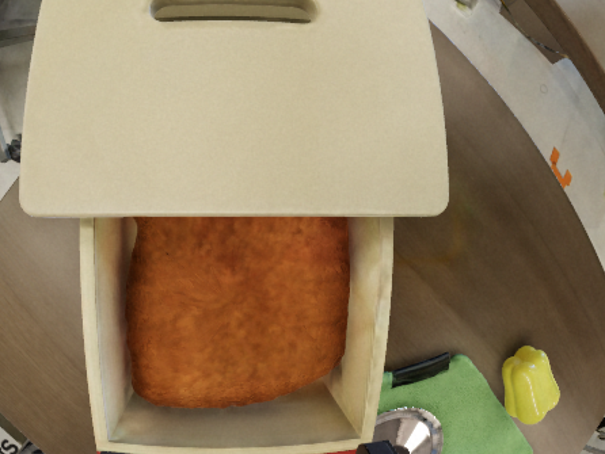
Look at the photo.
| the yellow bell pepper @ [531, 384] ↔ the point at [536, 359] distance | 2cm |
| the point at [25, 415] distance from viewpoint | 18cm |
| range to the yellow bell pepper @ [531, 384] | 23cm |
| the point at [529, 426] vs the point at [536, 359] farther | the point at [529, 426] |
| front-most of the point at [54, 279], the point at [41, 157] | the point at [41, 157] |
